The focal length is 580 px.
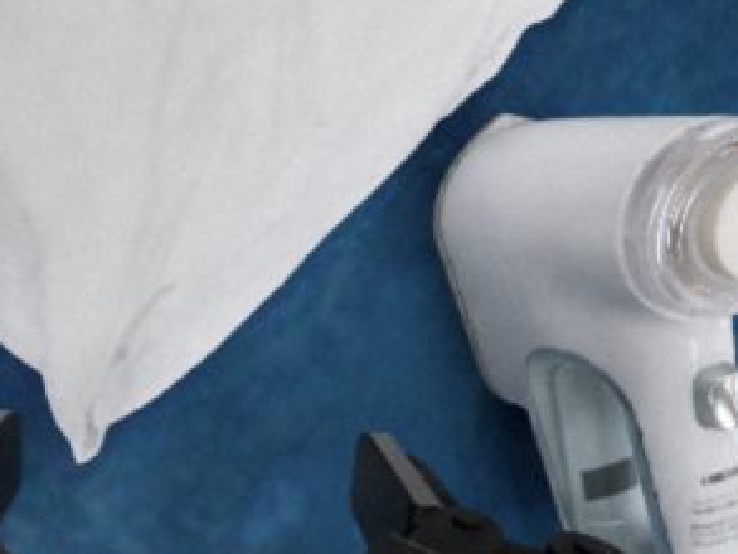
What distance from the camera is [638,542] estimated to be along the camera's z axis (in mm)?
278

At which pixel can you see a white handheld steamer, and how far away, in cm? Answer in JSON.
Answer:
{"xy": [630, 321], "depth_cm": 21.7}

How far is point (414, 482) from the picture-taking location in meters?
0.123

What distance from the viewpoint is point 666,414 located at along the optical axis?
0.221m

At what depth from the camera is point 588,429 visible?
0.274 meters

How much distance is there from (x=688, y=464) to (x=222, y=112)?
20.6 centimetres

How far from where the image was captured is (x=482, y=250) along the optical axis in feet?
0.827

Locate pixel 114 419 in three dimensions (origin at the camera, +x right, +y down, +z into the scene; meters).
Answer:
(-0.113, 0.063, 0.232)

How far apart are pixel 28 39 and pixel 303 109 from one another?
0.110 metres

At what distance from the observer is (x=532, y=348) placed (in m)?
0.251

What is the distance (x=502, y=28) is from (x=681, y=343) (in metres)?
0.142

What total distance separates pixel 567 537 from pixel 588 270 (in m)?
0.114

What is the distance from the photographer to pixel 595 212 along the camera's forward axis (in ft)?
0.661

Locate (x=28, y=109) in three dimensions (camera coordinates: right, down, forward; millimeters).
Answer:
(-132, -65, 204)

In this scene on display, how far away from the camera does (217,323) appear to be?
243mm
